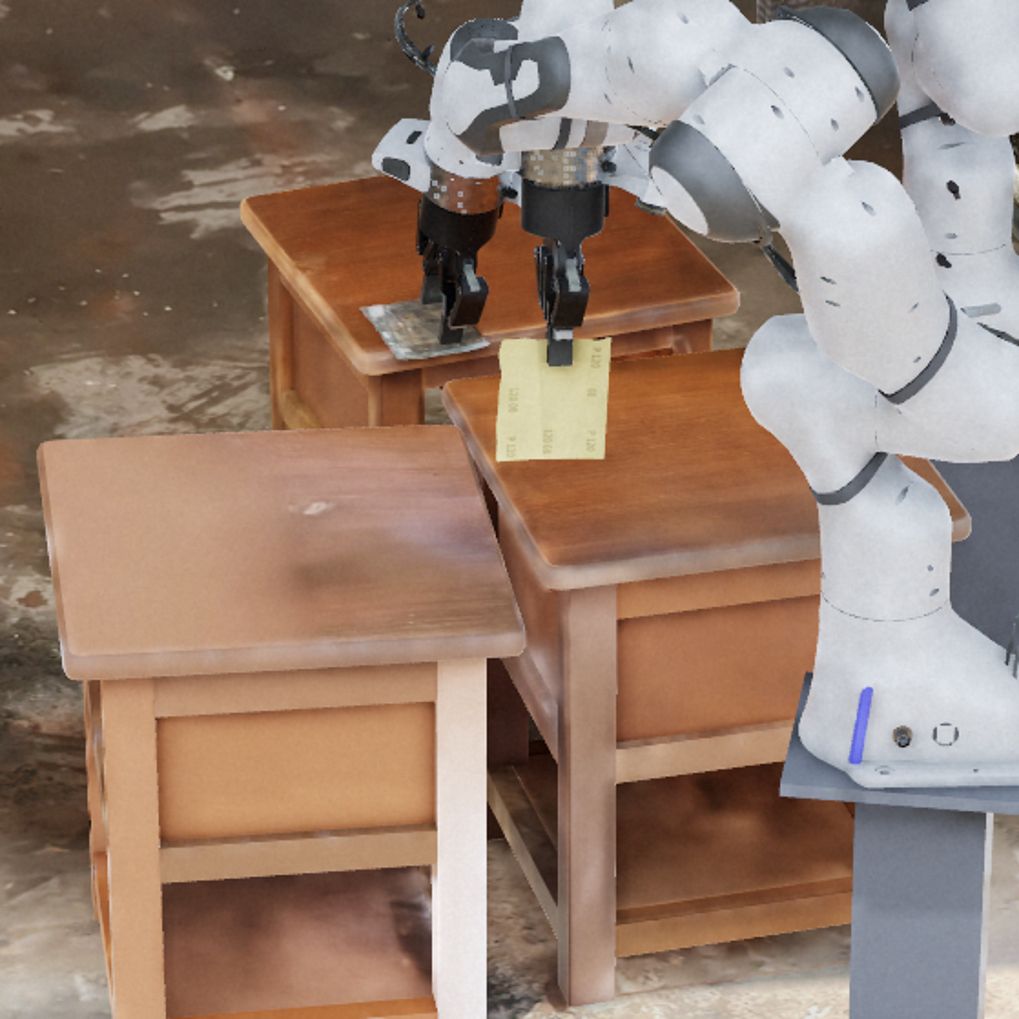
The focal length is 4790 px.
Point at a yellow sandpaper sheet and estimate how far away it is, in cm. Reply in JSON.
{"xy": [575, 423], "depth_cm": 436.0}
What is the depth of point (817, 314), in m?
3.85
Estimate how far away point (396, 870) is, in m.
4.58
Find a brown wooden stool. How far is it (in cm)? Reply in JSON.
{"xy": [310, 586], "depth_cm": 424.7}
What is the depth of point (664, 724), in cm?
441.2
